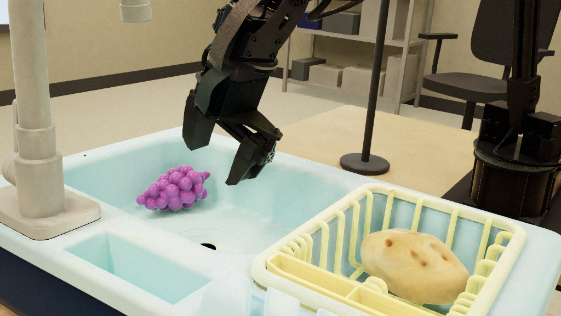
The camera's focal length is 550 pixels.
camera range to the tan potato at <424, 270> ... 0.371 meters.
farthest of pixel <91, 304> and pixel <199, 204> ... Pixel <199, 204>.
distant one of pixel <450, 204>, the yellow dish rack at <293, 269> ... Pixel <450, 204>.
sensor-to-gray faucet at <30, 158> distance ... 0.341 meters.
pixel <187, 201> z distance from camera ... 0.521 meters.
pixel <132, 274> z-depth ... 0.357 meters.
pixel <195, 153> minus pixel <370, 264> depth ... 0.160 meters.
